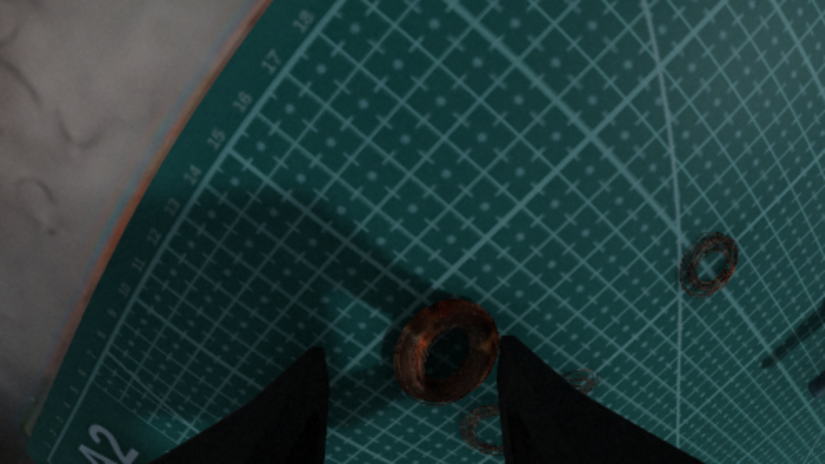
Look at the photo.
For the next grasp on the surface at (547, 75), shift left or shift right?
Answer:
I'm going with right.
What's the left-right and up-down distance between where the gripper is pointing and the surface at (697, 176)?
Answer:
Needs 6.4 centimeters right and 4.5 centimeters up to point at the surface at (697, 176).
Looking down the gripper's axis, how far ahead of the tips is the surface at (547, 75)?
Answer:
0.6 centimeters in the pointing direction.
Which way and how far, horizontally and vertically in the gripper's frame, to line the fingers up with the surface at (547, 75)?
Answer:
The in-plane displacement from the gripper axis to the surface at (547, 75) amounts to 2.7 centimeters right and 6.5 centimeters up.
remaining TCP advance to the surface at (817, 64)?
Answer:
Around 0.6 centimeters to go.
